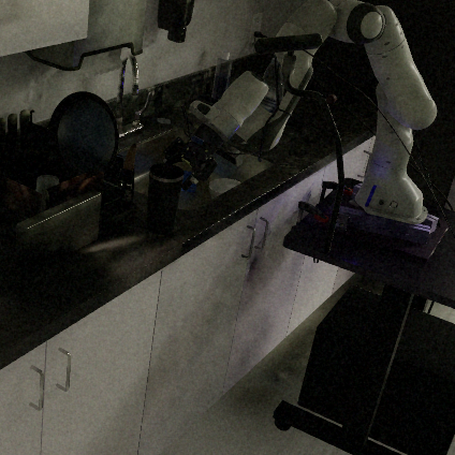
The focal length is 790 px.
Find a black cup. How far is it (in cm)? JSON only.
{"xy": [162, 197], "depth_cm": 194.5}
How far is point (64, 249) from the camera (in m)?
1.838
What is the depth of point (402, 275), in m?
2.223
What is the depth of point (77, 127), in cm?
205.5
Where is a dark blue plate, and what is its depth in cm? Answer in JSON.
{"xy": [92, 135], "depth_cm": 203.2}
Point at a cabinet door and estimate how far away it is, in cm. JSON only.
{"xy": [195, 332], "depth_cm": 228.2}
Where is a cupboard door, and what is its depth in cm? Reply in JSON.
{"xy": [318, 276], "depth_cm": 308.0}
